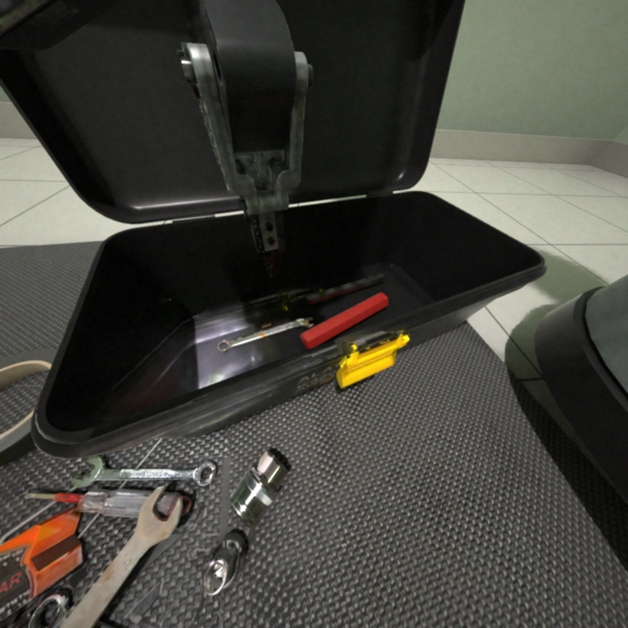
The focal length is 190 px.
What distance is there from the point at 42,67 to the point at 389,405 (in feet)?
1.359

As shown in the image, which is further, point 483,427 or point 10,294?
point 10,294

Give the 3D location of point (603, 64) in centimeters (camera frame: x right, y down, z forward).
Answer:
(106.8, -92.3, 68.9)

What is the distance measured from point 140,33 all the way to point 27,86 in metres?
0.092

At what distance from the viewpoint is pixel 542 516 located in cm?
16.3

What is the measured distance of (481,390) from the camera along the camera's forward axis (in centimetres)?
22.6

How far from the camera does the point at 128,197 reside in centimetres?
19.3

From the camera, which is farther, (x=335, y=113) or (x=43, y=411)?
(x=335, y=113)

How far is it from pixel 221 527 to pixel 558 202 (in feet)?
3.715

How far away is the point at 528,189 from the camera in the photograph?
0.679 m

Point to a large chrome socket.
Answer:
(262, 482)

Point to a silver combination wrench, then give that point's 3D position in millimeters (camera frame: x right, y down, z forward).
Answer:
[97, 470], at (-185, 134, 160)

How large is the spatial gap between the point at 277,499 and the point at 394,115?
0.455 metres

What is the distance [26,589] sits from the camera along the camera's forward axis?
113mm

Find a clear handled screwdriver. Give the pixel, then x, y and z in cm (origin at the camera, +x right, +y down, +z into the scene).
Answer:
(125, 503), at (-14.5, 14.6, 14.4)

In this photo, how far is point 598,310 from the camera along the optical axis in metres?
0.180

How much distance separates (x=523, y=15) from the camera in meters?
0.593

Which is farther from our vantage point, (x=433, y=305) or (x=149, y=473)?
(x=149, y=473)

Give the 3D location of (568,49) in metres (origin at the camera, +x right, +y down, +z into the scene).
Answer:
(0.894, -0.929, 0.655)

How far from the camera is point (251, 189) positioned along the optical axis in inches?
3.63

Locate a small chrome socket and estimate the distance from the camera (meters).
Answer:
[235, 551], 0.131 meters

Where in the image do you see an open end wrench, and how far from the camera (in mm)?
[88, 600], 115 mm
